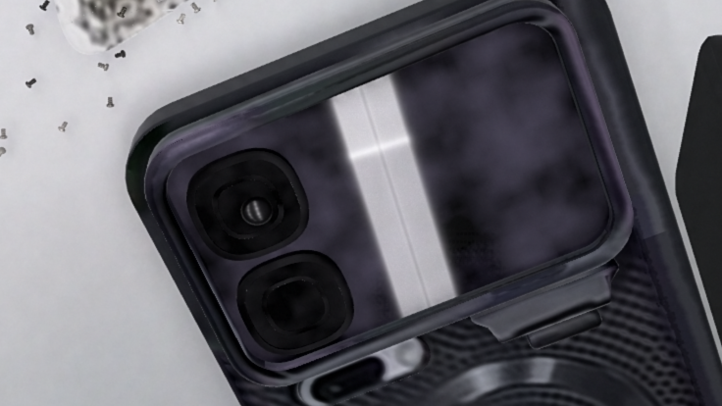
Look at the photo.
To bring the fingertips to the black phone case located at <315, 241>, the gripper must move 0.3 centimetres right, 5.5 centimetres down and 5.9 centimetres forward.
With the gripper as reference, the spot at <397, 229> sits to the right.
Taken left-right from the claw, the spot at <415, 296> is located 1.9 centimetres right.
